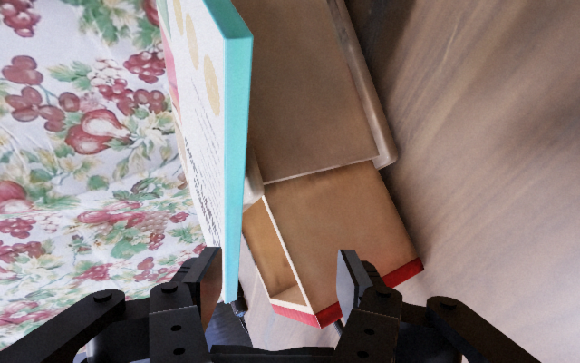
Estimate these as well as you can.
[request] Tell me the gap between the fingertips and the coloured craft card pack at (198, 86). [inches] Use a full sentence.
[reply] The Euclidean distance from the gripper fingertips to the coloured craft card pack at (198, 86) is 4.9 inches.
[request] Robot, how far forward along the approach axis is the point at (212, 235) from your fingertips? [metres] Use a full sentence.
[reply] Counting only the direction the gripper points, the point at (212, 235) is ahead of the jaw tips by 0.159 metres.
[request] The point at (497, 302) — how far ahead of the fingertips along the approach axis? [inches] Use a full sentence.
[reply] The remaining forward travel before the fingers are even with the point at (497, 302) is 1.5 inches.
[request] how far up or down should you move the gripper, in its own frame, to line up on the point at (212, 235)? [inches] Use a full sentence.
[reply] The up/down offset of the point at (212, 235) from the tool axis, in the end effector's frame, is 1.5 inches down.
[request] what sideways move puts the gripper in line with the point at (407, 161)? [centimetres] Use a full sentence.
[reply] For the fingers to line up with the point at (407, 161), the hand should shift 8.6 centimetres right.
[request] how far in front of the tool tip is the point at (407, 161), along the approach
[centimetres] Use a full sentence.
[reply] Depth-wise, along the approach, the point at (407, 161) lies in front of the fingers by 9.6 centimetres.
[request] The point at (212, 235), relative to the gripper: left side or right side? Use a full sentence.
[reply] To center on the point at (212, 235), the arm must translate left.
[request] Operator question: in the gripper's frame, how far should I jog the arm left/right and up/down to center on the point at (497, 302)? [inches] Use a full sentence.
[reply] To center the point at (497, 302) on the tool axis, the gripper moves 4.8 inches right and 1.4 inches down.
